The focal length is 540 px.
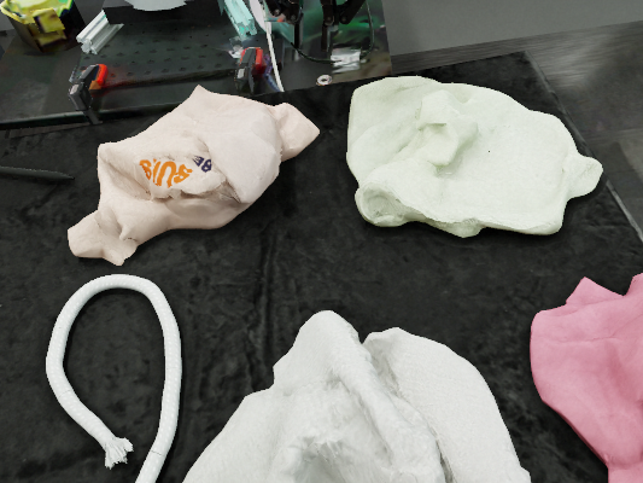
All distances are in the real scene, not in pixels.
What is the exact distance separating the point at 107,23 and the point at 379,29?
1.336ft

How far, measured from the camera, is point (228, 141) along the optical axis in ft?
1.62

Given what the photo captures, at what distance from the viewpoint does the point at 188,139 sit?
50.2 centimetres

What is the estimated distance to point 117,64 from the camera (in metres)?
0.78

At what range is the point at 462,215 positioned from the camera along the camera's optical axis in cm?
49.6

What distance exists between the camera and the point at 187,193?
50.2cm

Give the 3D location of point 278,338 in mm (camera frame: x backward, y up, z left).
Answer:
(-471, -85, 38)

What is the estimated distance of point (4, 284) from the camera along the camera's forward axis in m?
0.54

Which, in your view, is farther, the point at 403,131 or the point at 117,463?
the point at 403,131

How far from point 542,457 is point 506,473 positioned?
88 mm

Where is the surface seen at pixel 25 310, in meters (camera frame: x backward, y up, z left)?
(-0.512, -0.066, 0.283)

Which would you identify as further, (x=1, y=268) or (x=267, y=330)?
(x=1, y=268)

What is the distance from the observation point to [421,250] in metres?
0.51

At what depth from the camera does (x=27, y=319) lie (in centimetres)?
50.6

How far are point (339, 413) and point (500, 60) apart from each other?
51.5cm

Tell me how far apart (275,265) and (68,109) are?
0.44m

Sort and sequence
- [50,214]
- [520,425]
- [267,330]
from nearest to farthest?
1. [520,425]
2. [267,330]
3. [50,214]

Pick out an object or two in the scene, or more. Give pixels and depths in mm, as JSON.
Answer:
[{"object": "pale green cloth", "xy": [500, 174], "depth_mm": 536}, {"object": "peach cloth", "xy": [173, 172], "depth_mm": 508}, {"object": "white rope", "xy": [173, 361], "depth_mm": 450}, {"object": "pen", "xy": [13, 170], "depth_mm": 616}]
